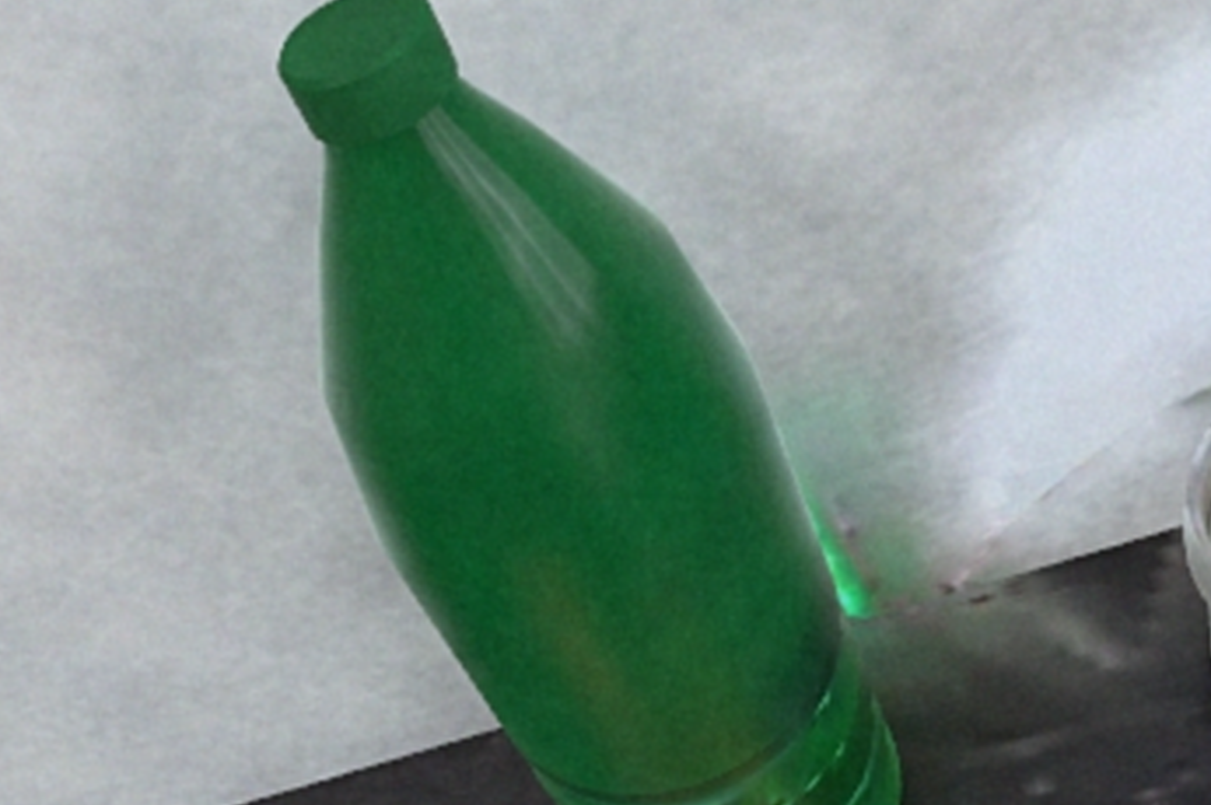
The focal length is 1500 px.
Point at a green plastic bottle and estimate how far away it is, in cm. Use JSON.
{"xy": [526, 502], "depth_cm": 29.3}
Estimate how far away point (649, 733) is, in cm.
33.9
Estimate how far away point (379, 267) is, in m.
0.28
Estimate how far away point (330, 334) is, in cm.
30.0
